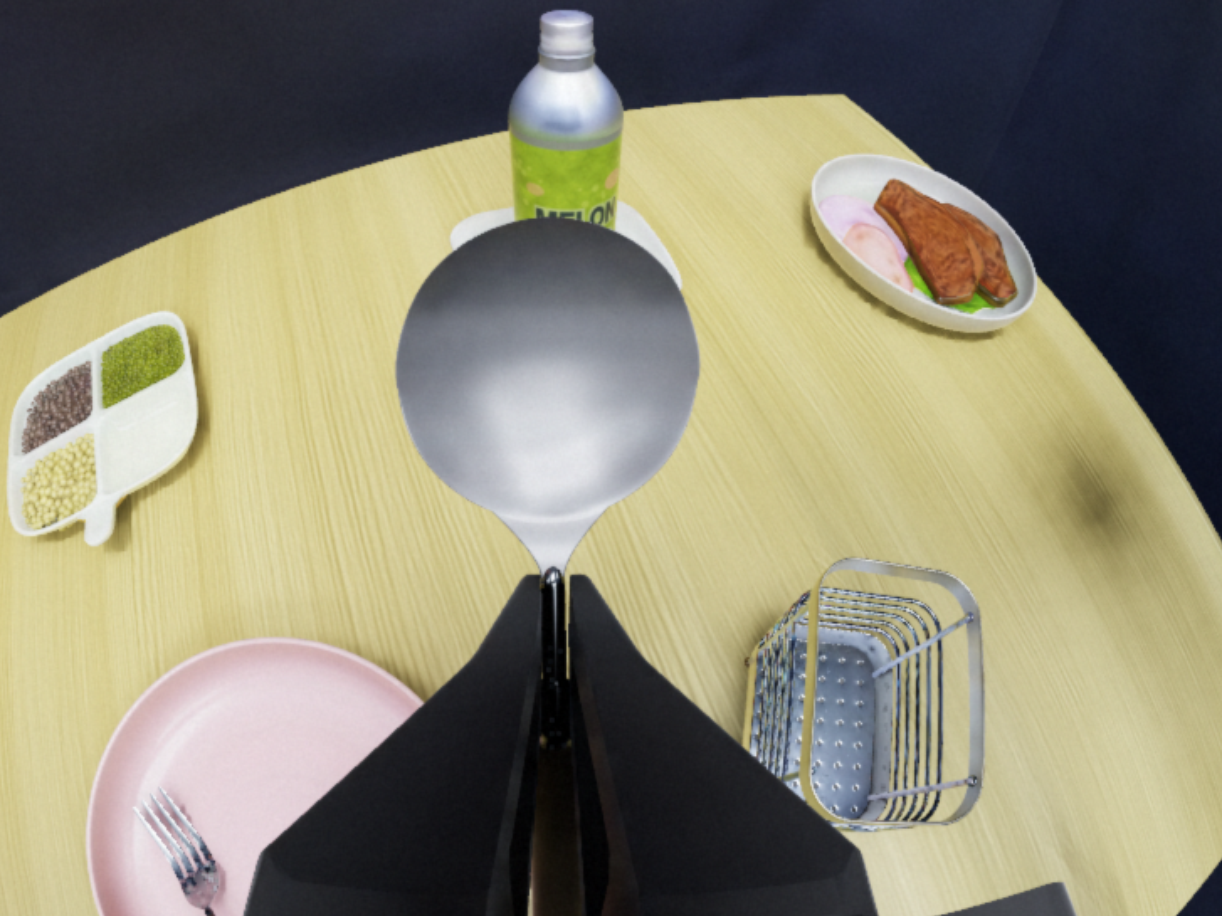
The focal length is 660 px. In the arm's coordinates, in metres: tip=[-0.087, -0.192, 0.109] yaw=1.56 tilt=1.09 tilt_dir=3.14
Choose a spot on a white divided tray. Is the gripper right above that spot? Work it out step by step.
White divided tray: at (152, 439)
Going straight down, the gripper lands at: (555, 745)
Gap right in the image ≈ -0.264 m
Gap up in the image ≈ 0.177 m
Image right, in the arm's axes = (cos(yaw), sin(yaw)) = (cos(1.56), sin(1.56)) = (0.011, 1.000)
Image up, in the arm's axes = (-sin(yaw), cos(yaw)) = (-1.000, 0.011)
Move = gap right · image right + gap up · image up = -0.264 · (0.011, 1.000) + 0.177 · (-1.000, 0.011) = (-0.180, -0.262) m
Goal = tip + move = (-0.087, -0.192) + (-0.180, -0.262) = (-0.267, -0.454) m
Distance to move = √((-0.180)² + (-0.262)²) = 0.318 m
Lined up (within 0.02 m)? 0.318 ≥ 0.02, so no
